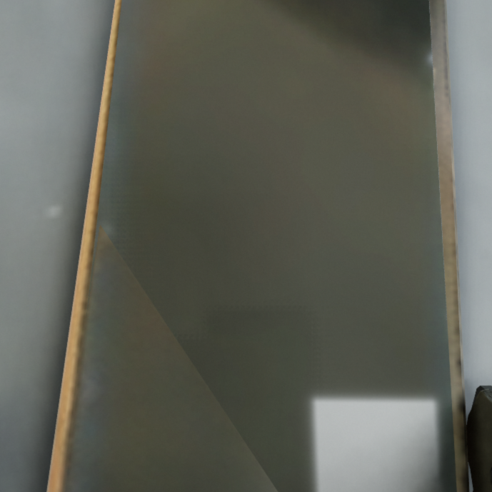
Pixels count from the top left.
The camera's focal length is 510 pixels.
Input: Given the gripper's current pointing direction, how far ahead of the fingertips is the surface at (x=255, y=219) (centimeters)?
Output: I'd say 2.0 centimeters.
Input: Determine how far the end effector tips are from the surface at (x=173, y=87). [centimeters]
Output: It's 6.5 centimeters.
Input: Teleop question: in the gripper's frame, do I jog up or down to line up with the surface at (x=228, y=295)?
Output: Move the gripper up.
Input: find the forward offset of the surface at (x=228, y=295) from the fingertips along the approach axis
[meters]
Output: 0.011 meters or so.
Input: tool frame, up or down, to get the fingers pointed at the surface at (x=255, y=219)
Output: Shift up.
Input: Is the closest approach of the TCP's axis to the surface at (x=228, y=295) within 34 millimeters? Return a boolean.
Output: True
